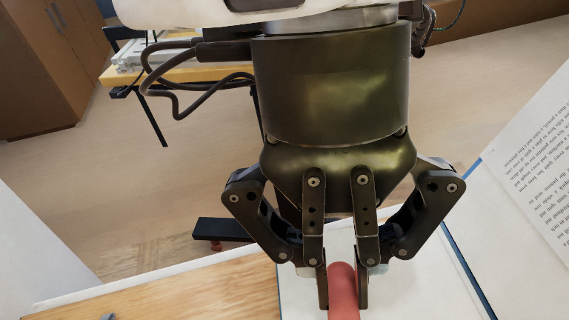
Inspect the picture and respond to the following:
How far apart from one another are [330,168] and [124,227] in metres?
1.398

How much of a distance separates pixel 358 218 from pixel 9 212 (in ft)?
1.193

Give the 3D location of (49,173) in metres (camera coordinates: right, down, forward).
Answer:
(-1.169, 0.068, 1.709)

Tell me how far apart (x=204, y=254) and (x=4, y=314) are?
938 mm

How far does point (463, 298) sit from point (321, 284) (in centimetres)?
12.5

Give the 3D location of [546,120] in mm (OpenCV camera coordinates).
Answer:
(179, -27, 235)

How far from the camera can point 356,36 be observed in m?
0.130

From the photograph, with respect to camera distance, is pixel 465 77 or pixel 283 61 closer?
pixel 283 61

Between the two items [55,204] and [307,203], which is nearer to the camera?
[307,203]

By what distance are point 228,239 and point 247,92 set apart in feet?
3.556

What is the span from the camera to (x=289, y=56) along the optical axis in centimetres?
13.8

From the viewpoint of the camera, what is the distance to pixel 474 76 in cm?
181.3

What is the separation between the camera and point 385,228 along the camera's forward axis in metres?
0.211

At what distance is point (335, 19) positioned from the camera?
13.3cm

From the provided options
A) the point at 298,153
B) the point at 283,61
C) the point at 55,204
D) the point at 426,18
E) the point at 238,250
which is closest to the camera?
the point at 283,61

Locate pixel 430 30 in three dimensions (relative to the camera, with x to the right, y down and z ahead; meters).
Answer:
(0.145, -0.129, 0.341)

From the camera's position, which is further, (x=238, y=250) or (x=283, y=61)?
(x=238, y=250)

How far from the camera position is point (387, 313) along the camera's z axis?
0.261 metres

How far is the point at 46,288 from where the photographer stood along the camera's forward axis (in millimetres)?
379

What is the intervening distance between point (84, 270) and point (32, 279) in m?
0.100

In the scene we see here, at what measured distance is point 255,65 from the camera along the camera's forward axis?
0.159 metres

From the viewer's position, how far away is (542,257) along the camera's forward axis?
0.729 feet

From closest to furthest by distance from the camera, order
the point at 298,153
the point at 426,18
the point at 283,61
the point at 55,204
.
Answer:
the point at 283,61 < the point at 298,153 < the point at 426,18 < the point at 55,204
